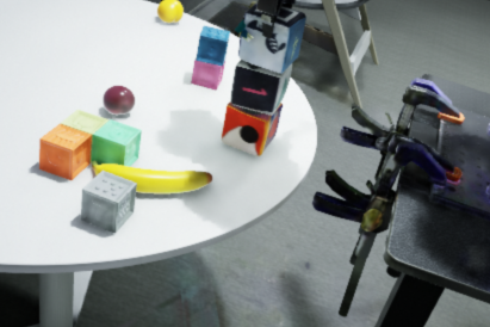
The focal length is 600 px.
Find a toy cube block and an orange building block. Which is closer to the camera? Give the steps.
Toy cube block: at (248, 124), depth ≈ 102.1 cm
Orange building block: at (73, 155), depth ≈ 86.4 cm
Depths: 86.4 < 102.1
Closer: orange building block
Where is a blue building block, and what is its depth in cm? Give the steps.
Position in the image: (210, 44)
Endpoints: (209, 63), (216, 28)
Apparent span = √((216 − 209)² + (63 − 28)²) = 36 px
True span ≈ 7.2 cm
Distance from the camera = focal length × true span ÷ apparent span = 600 × 7.2 ÷ 36 = 120.0 cm
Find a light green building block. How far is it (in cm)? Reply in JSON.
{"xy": [85, 124], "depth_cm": 92.0}
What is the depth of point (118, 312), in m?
1.660
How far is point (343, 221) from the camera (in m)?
2.241
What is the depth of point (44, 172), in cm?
89.2
